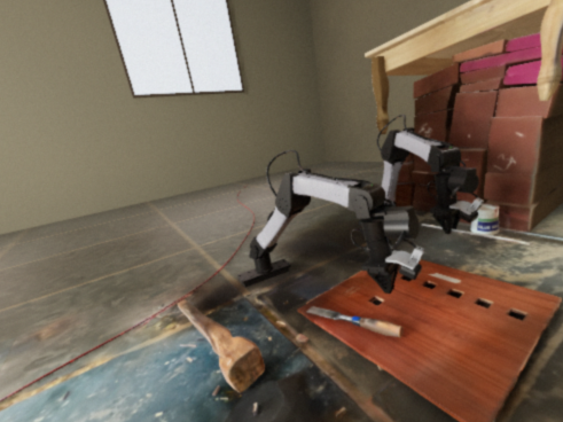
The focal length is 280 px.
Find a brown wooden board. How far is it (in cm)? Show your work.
Pixel: (443, 333)
Edge pixels: (356, 275), (523, 368)
Size in the image = sqrt((523 - 356)**2 + (368 - 275)**2) = 191 px
Actual size ~ 47.1 cm
Distance = focal length * actual size / size in the image = 280 * 47.1 / 191 = 69.0 cm
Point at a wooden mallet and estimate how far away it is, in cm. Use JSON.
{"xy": [244, 366], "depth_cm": 59.9}
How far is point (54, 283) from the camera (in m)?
1.284
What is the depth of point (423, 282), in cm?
85.1
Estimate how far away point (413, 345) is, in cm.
62.4
